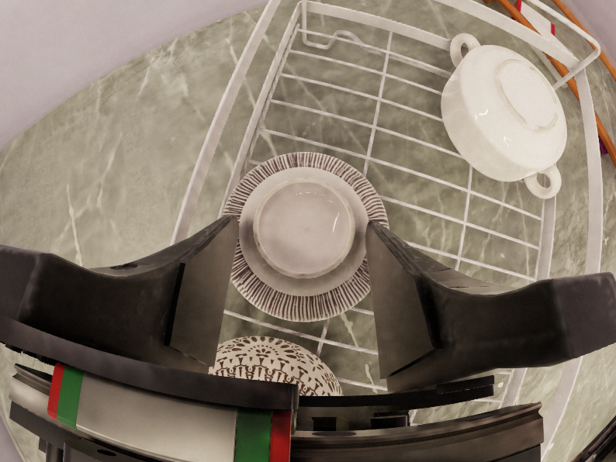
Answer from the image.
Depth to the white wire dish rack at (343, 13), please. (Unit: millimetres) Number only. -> 232
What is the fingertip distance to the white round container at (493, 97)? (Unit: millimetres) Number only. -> 157
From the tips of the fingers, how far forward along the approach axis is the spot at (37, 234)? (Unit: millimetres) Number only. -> 35
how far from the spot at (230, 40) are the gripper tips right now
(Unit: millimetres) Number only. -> 251
